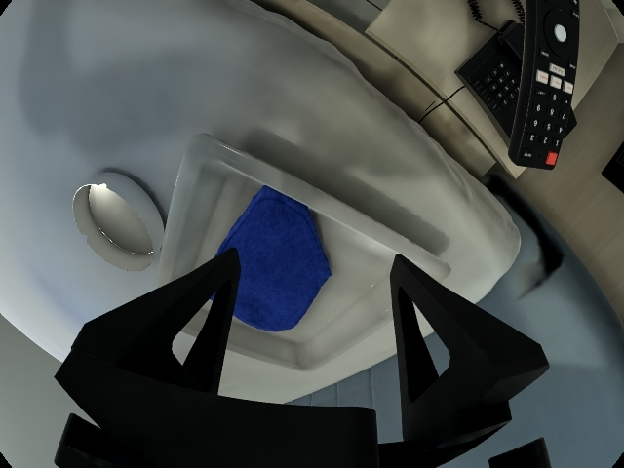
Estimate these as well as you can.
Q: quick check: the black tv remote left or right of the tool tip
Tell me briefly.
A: Relative to the end effector, the black tv remote falls on the right.
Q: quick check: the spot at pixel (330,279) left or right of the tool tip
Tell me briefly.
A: Relative to the end effector, the spot at pixel (330,279) falls on the right.
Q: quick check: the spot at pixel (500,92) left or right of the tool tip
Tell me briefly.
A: Relative to the end effector, the spot at pixel (500,92) falls on the right.
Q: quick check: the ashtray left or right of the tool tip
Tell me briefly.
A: Relative to the end effector, the ashtray falls on the left.
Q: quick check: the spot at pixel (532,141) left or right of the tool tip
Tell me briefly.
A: Relative to the end effector, the spot at pixel (532,141) falls on the right.
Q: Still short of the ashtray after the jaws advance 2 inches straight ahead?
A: yes
